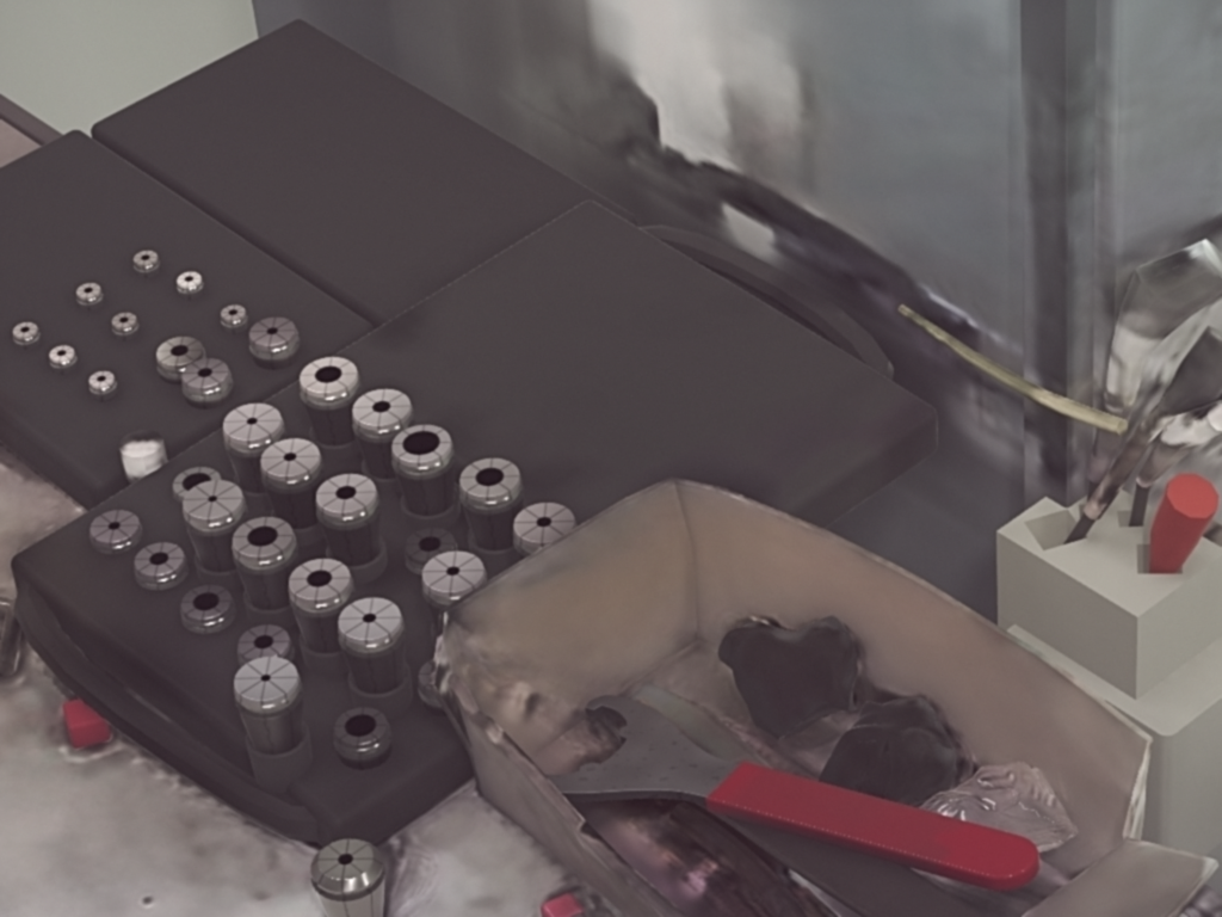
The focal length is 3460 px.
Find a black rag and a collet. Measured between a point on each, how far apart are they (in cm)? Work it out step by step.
Black rag: at (809, 664), depth ≈ 152.4 cm
Collet: at (485, 511), depth ≈ 159.8 cm
Offset in the image plane ≈ 16.0 cm
Depth offset = 159.8 − 152.4 = 7.4 cm
Total distance = √(offset in the image plane² + depth offset²) = √(16.0² + 7.4²) = 17.6 cm
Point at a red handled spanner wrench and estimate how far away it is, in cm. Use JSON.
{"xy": [969, 855], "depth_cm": 141.4}
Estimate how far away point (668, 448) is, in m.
1.674
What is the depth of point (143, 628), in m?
1.610
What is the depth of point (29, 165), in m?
1.923
